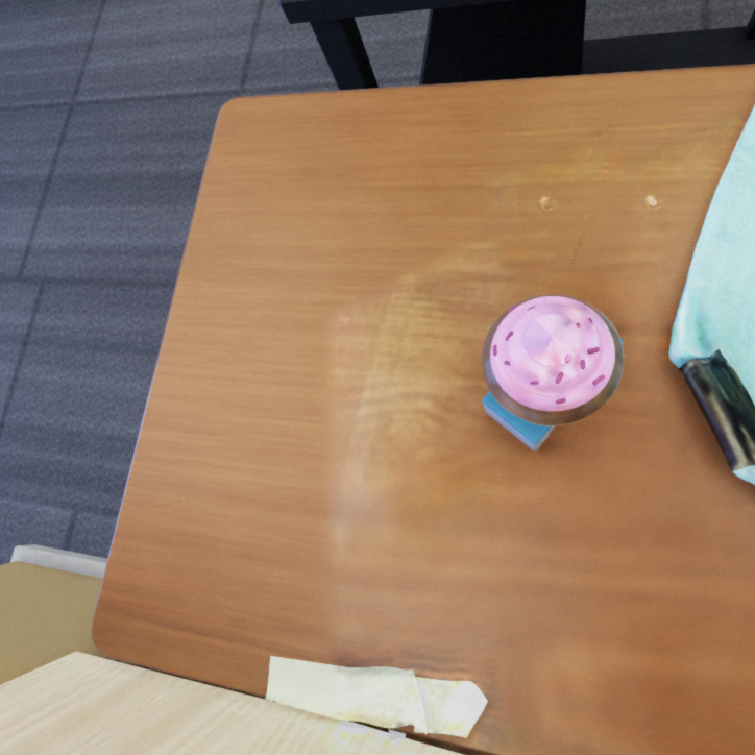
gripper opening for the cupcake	0.053 m
